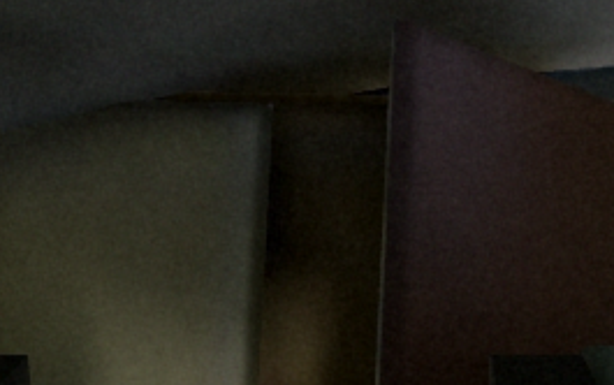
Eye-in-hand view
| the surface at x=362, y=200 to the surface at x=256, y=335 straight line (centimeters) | 2.2 |
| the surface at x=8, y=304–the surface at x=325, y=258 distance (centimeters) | 3.8 |
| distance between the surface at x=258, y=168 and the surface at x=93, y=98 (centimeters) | 2.1 |
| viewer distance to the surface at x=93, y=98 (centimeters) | 10.9 |
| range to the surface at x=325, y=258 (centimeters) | 11.4 |
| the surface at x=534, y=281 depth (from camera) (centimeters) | 8.9 |
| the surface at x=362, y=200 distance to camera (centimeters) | 11.3 |
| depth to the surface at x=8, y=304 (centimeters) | 10.9 |
